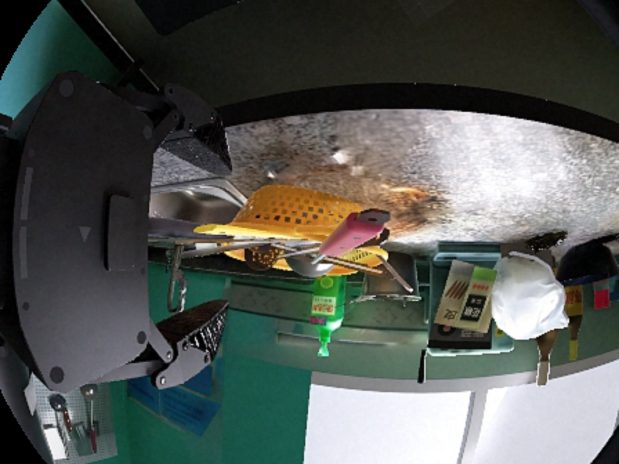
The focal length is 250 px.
1. you're the gripper. is the yellow basket at 285,196 less than 5.1 cm from your fingertips? Format: JSON
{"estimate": false}
2. Point 214,250 on the left side of the tool? Format: JSON
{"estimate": true}
3. Tell the distance of the fingers tips to point 382,286. I need it in centimeters. Roughly is fine. Format: JSON
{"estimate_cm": 43}
